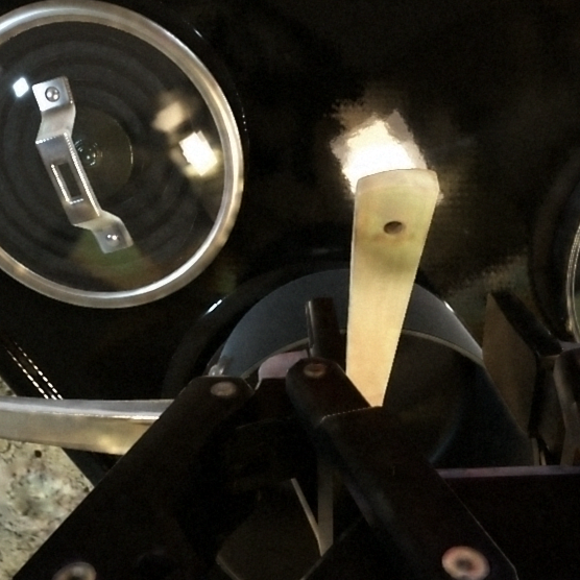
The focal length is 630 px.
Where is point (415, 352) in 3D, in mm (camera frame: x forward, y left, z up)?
(407, -82, -41)

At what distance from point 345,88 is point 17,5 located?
0.191 meters

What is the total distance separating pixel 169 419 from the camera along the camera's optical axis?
0.110 m

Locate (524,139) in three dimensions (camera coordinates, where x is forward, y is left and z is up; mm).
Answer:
(382, -143, 92)

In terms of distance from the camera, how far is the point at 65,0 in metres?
0.338

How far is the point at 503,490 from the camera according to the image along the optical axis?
9.5 centimetres

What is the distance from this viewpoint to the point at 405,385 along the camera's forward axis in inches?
16.32

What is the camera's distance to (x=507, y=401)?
15.4 cm

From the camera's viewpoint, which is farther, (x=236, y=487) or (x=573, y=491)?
(x=236, y=487)

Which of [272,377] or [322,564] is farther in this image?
[272,377]

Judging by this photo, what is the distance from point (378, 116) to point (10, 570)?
1.601ft

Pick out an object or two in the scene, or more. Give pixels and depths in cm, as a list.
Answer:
- wooden spatula [393,237]: 21.6 cm
- glass lid [77,198]: 33.7 cm

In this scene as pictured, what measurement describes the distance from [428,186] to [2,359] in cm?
33.3

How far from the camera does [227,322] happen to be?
42.1 cm

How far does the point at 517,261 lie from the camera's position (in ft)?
1.328

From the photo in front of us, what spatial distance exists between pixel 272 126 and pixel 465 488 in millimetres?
314

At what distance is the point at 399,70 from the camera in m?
0.370

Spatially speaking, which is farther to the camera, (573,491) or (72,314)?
(72,314)
